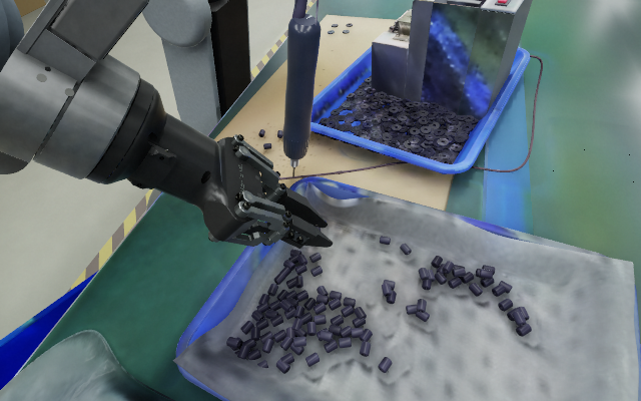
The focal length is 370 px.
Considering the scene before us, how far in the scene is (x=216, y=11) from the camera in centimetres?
75.3

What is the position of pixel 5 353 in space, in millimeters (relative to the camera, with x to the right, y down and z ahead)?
(-721, 349, 840)

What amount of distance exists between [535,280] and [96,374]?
409 millimetres

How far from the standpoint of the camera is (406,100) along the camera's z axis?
556mm

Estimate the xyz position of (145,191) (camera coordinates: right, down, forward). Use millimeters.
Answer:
(-774, -38, 1626)

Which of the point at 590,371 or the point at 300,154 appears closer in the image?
the point at 590,371

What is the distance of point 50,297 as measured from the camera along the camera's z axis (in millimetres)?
1297

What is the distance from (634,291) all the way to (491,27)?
12.29 inches

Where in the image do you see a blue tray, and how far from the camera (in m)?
[483, 130], 0.463 m

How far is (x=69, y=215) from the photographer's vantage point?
5.152ft

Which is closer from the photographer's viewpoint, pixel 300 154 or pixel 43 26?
pixel 43 26

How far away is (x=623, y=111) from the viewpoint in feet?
1.700

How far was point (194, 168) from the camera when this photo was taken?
23.9 centimetres

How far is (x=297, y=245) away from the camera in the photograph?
1.029ft

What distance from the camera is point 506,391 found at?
28.9 centimetres

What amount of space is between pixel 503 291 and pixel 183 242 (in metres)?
0.342

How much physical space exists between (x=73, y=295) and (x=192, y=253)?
693 mm

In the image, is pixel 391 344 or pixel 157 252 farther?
pixel 157 252
